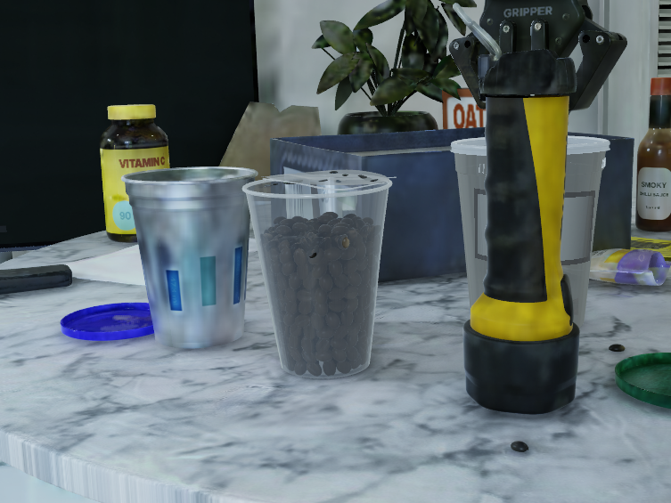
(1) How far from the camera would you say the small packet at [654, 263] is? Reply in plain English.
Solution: Close to 77.8 centimetres.
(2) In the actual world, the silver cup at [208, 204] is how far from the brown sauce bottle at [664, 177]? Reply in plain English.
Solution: About 61.7 centimetres, straight-line.
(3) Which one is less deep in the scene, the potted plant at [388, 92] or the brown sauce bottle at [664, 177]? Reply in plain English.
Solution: The brown sauce bottle is closer.
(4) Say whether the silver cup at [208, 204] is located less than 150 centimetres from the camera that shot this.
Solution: Yes
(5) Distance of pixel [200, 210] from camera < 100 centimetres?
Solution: Yes
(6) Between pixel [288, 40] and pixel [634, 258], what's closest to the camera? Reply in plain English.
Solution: Pixel [634, 258] is closer to the camera.
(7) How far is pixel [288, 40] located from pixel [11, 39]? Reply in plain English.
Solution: It comes to 56.2 centimetres.
